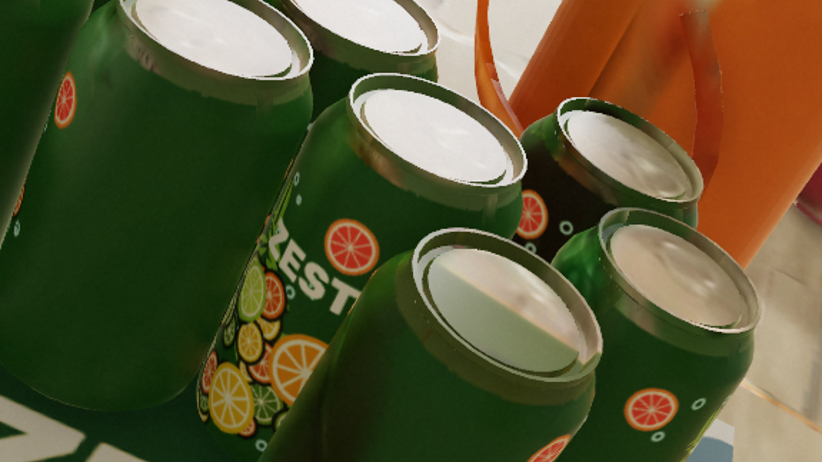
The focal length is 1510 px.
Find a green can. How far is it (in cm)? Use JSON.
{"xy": [105, 295], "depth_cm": 41.5}
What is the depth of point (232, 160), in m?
0.403
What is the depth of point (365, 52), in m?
0.452
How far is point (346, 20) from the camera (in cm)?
46.5
